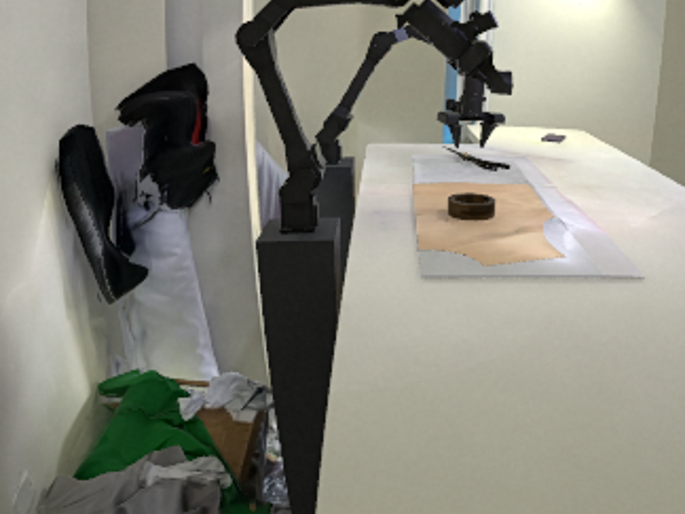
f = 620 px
The depth of the white sheet at (576,225) is 112cm.
The depth of the black bag at (170,157) is 184cm.
The depth of the surface at (328,151) is 170cm.
The depth of the surface at (254,491) is 149cm.
The depth of the surface at (508,248) is 99cm.
